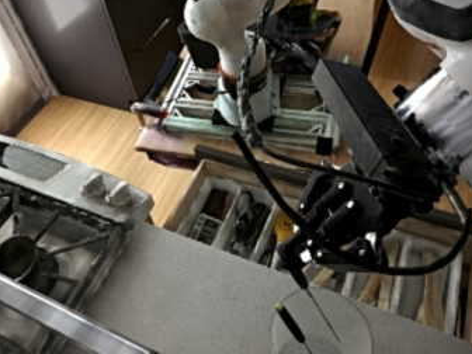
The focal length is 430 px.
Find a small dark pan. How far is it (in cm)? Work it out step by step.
Pixel: (23, 250)
Opposite edges: (5, 240), (37, 256)
Span in pixels = √((37 − 5)² + (256 − 240)²) = 36 px
Actual span ≈ 7.2 cm
Distance from the camera = focal length × actual span / span in pixels = 430 × 7.2 / 36 = 86.0 cm
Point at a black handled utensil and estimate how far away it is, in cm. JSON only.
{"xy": [302, 281], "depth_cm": 45.7}
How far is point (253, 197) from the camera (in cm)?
104.2
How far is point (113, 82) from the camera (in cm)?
229.5
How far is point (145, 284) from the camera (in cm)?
78.4
